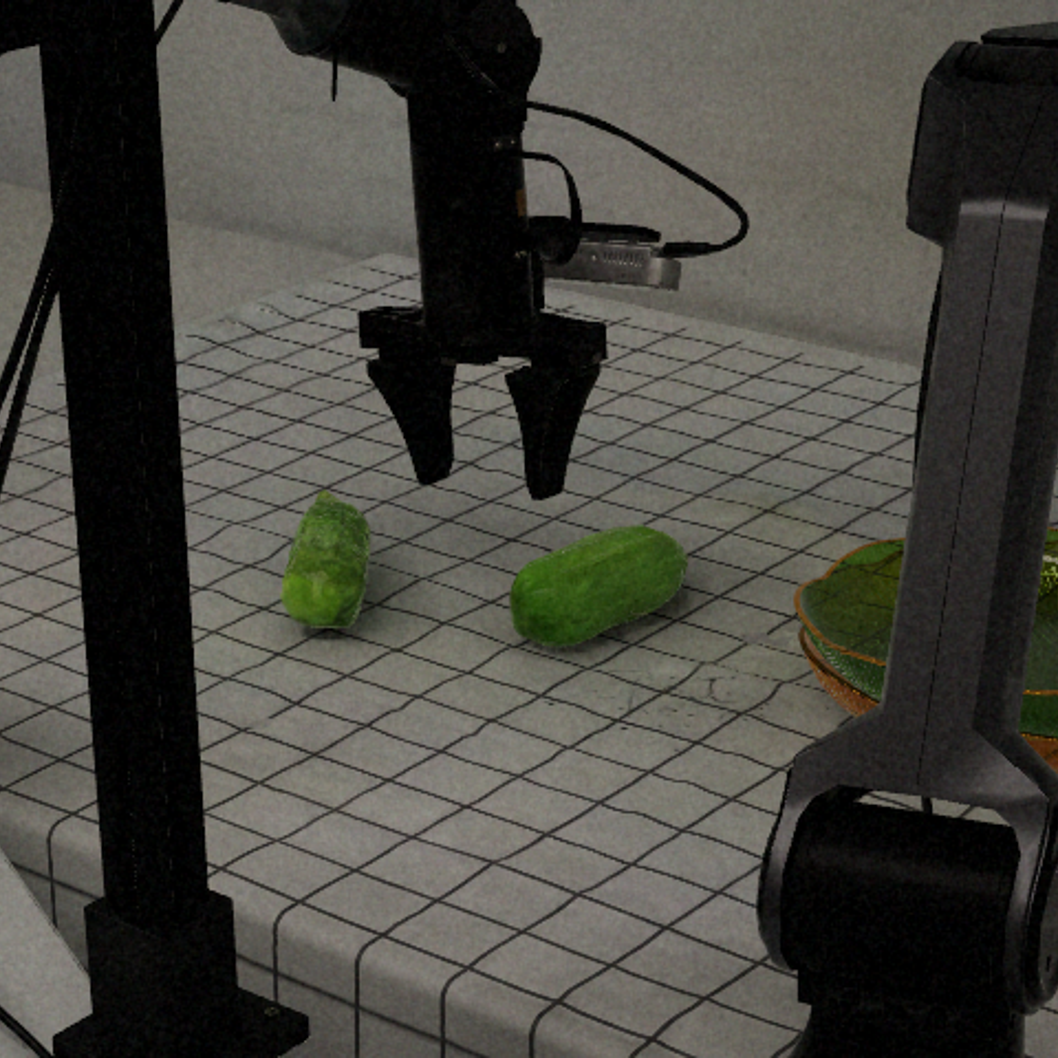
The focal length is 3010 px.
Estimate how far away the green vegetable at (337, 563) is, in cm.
161.5
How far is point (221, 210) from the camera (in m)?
2.36
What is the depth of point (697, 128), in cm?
203.4
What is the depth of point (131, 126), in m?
1.07
